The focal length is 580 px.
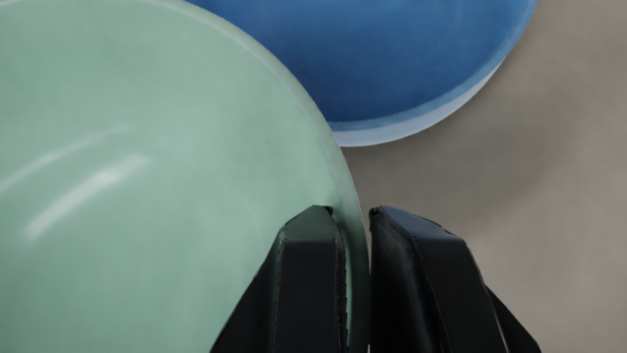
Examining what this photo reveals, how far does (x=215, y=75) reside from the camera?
0.423 feet

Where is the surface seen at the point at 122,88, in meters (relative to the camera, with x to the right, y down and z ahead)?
(-0.048, -0.022, 0.146)

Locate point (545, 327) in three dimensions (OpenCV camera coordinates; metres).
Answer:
(0.082, 0.053, 0.207)

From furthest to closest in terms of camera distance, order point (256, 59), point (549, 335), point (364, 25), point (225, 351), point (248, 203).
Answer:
point (364, 25)
point (549, 335)
point (248, 203)
point (256, 59)
point (225, 351)

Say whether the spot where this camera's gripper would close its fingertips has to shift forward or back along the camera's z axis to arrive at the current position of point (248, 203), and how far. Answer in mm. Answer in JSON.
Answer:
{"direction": "forward", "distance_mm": 38}

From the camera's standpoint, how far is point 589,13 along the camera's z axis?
24.9 cm

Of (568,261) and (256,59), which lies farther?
(568,261)

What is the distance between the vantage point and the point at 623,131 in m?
0.228

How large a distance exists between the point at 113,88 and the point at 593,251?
0.570ft

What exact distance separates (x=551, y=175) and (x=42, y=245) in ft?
0.589

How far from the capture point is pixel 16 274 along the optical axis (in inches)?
6.14

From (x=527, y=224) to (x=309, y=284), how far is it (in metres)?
0.173

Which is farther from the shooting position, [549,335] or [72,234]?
[549,335]

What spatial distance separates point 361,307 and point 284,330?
1.20 inches

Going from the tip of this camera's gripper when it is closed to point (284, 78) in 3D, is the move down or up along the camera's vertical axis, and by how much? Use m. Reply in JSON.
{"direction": "up", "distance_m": 0.027}

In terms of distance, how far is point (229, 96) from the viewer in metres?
0.132

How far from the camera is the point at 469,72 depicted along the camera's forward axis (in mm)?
225

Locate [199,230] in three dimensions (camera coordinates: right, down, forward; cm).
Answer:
(-3.0, 1.4, 15.3)

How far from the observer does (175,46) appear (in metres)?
0.128

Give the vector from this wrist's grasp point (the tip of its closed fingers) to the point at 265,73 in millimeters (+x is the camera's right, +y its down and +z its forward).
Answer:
(-14, -28, 3)

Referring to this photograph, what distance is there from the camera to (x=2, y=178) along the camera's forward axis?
15.5 cm

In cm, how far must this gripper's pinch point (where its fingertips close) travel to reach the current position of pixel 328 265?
3.7

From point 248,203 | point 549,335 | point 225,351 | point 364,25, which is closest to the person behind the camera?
point 225,351

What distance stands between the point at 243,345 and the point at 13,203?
115mm

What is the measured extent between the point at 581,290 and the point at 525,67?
0.307 ft

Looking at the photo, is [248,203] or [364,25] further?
[364,25]

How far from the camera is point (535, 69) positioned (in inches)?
9.59
